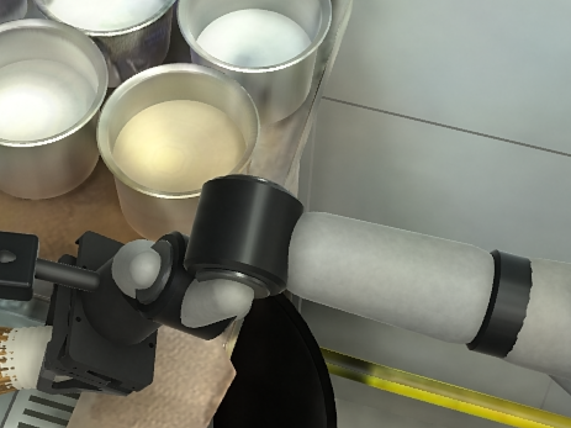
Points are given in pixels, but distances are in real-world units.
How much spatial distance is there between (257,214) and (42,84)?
40.1 centimetres

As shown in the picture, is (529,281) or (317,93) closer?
(529,281)

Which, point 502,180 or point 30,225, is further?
point 502,180

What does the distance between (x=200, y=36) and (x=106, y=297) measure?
14.16 inches

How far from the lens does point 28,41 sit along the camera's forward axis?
1.282m

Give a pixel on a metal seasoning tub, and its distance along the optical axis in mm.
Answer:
(19, 106), 1273 mm

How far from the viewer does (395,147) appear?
1.612m

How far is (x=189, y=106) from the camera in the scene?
1.276m

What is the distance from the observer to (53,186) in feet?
4.186

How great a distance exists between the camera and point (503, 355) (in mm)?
976

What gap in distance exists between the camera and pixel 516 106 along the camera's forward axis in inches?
59.43

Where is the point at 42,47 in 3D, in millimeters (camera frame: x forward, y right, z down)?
(1288, -196, -135)

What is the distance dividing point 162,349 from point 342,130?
0.458 meters

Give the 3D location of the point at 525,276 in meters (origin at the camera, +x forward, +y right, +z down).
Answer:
(0.964, 0.144, 0.038)

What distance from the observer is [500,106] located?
1.516 m

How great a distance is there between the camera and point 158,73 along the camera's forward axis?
125.1cm

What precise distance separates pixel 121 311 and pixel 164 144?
23.7cm

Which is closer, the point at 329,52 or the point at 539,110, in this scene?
the point at 329,52
